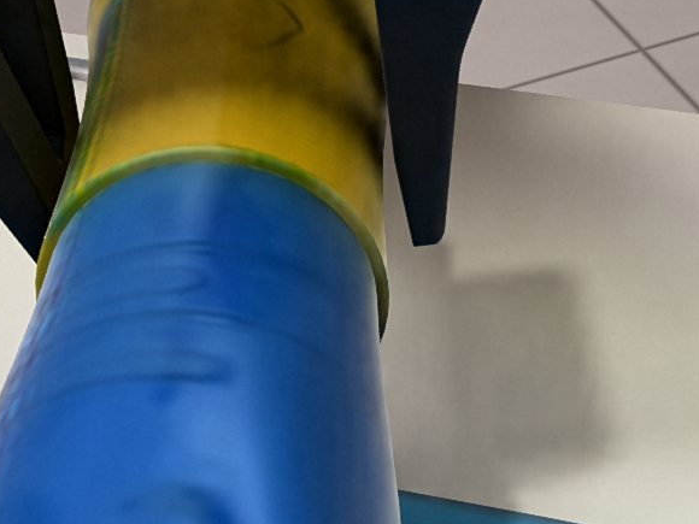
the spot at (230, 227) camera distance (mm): 212
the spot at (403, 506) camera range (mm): 293
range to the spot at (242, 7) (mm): 249
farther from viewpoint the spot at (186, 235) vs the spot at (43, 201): spot at (43, 201)
